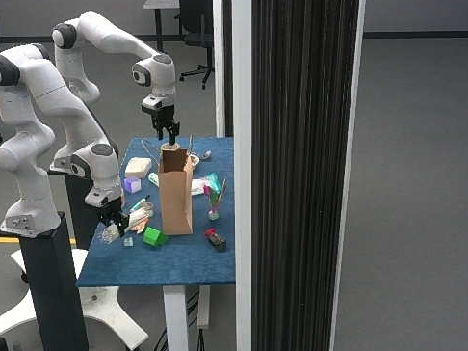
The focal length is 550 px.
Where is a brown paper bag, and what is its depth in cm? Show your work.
Position in the image: (172, 215)
Edges: (166, 150), (170, 235)
Size in the image = sqrt((170 - 166)^2 + (235 - 150)^2) = 85 px
Actual size ≈ 33.1 cm
Distance from the camera = focal length * actual size / size in the image = 550 * 33.1 / 85 = 214.2 cm
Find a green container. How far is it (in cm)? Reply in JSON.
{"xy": [150, 238], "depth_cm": 204.0}
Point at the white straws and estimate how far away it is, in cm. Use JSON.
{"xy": [139, 215], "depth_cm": 204.9}
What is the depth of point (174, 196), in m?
2.048
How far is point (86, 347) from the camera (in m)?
2.528
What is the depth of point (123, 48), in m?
2.184
